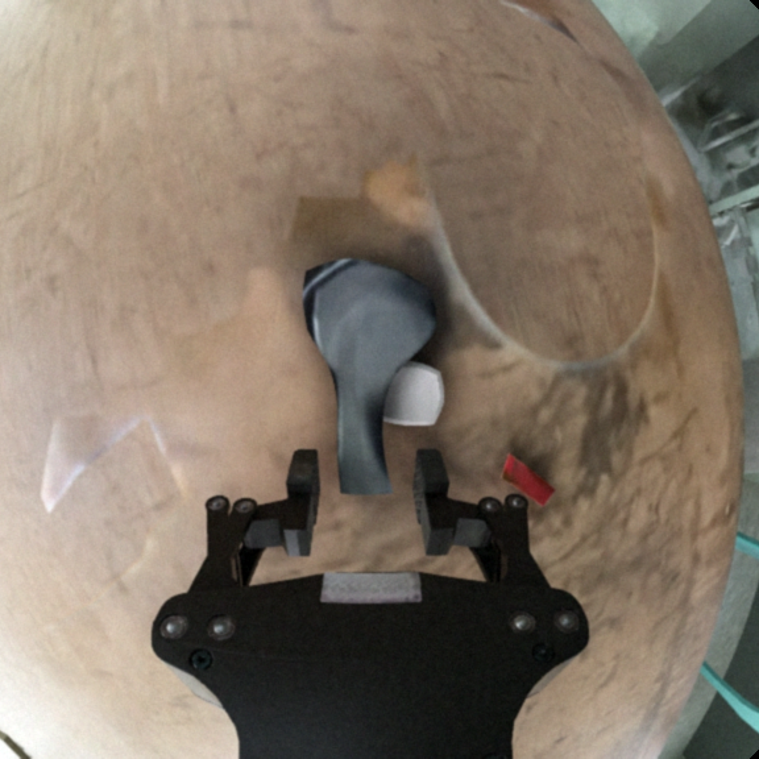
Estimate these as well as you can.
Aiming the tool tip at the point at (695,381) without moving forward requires 16.2 cm right and 2.5 cm up.
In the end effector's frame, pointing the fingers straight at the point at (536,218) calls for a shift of 6.8 cm right and 8.6 cm up.
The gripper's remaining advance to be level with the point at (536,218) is 4.4 cm.
